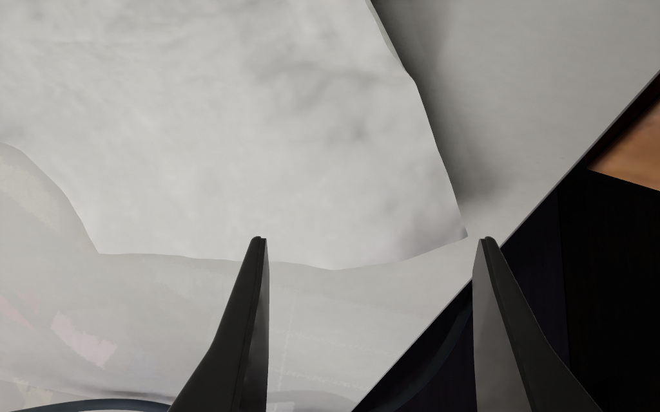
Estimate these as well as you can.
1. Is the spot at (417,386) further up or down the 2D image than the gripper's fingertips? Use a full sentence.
The spot at (417,386) is further down in the 2D image.
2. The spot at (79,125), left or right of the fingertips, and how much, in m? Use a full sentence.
The left/right gap between the gripper fingers and the spot at (79,125) measures 0.101 m left.
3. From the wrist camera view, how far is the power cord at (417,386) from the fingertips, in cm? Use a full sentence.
The power cord at (417,386) lies roughly 40.4 cm from the fingertips.
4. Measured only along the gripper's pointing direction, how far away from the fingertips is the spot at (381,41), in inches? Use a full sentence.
The remaining forward travel before the fingers are even with the spot at (381,41) is 2.4 in.
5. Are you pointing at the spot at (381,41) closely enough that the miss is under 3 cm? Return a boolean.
true
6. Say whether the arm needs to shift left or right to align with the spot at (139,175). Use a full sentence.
The side of the gripper that the spot at (139,175) is on is the left.
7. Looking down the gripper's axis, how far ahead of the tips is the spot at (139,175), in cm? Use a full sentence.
Along where the gripper points, the separation between its tips and the spot at (139,175) is 10.5 cm.
